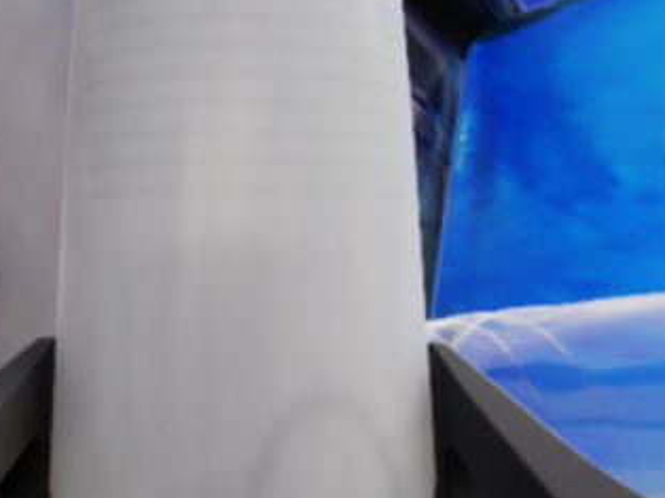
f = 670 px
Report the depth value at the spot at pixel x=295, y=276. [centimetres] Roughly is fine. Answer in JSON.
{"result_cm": 9}

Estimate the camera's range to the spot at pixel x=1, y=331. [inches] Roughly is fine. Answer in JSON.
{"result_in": 9}

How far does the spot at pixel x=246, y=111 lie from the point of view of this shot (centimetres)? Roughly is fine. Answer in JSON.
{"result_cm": 9}

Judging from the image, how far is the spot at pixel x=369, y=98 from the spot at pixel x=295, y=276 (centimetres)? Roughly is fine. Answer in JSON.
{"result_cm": 3}

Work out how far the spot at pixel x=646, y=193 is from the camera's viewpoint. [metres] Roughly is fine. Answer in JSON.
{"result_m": 0.37}

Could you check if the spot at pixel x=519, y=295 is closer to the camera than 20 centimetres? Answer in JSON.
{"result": false}

